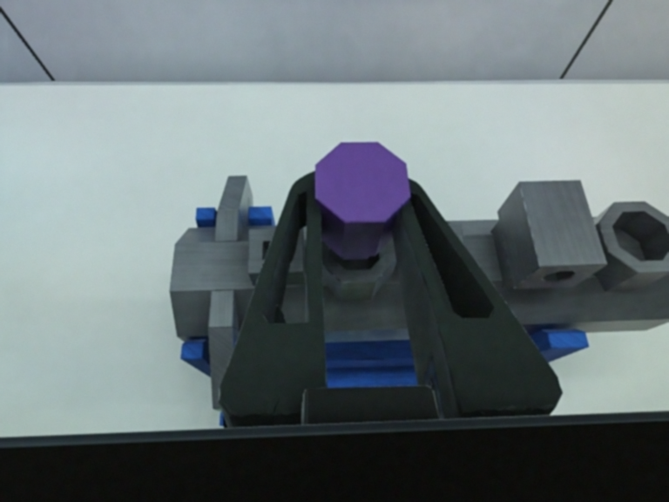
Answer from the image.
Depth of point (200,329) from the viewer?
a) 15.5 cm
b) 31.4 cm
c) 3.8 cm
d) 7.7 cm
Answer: a
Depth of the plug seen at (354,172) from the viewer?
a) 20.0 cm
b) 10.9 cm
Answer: b
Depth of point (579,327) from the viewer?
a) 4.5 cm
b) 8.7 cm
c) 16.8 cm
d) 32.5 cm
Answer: c
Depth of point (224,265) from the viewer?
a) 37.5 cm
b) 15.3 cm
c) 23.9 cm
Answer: b
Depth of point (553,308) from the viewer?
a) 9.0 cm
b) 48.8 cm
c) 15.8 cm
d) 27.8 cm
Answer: c
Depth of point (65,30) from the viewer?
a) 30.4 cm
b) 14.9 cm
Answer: a
